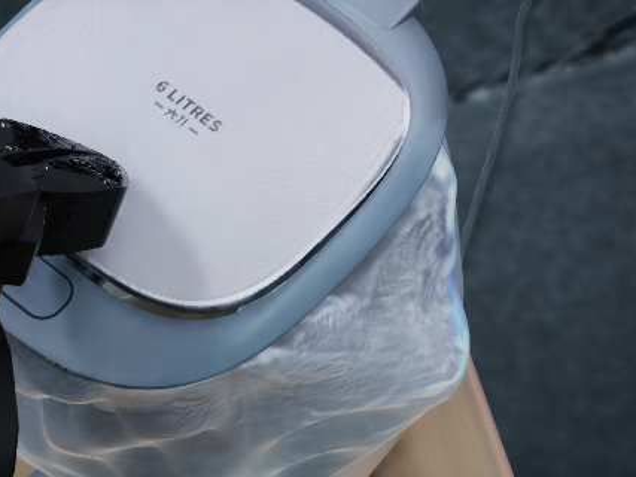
what is distance of the surface at (322, 400) to the camera
Round it.
107 centimeters from the camera.
The surface at (161, 267) is how far from the camera? Round it.
Looks like 104 centimeters.
The surface at (393, 81) is less than 220 centimeters from camera, true? Return a boolean.
true
For this image, determine the depth of the surface at (268, 452). Round it.
That's 110 centimeters.
What distance separates the surface at (322, 400) from the surface at (309, 38)? Round it.
Approximately 15 centimeters.
Work out how far the surface at (309, 38) is from the camera's viewpoint. Round it.
Its depth is about 109 centimeters.
